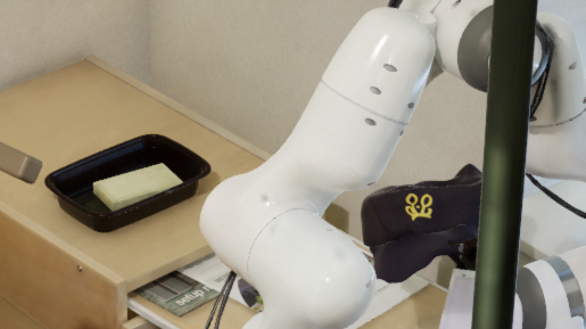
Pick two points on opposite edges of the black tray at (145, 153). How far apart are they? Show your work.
True size ≈ 21.9 cm
Edges: (62, 209), (196, 153)
Size in pixels = √((196 - 62)² + (209 - 153)²) = 145 px
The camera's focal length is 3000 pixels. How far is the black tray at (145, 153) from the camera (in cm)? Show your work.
Depth = focal length × true size / size in pixels = 3000 × 21.9 / 145 = 453.1 cm
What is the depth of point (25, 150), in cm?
444.0
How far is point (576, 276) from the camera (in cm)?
356.9
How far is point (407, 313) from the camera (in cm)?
412.8
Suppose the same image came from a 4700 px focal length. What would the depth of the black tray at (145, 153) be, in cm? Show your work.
Depth = focal length × true size / size in pixels = 4700 × 21.9 / 145 = 709.9 cm
